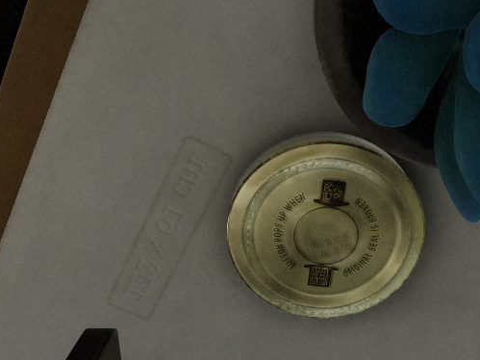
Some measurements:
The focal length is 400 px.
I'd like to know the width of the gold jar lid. A grasp on the gold jar lid requires a jaw opening of about 6.5 cm.
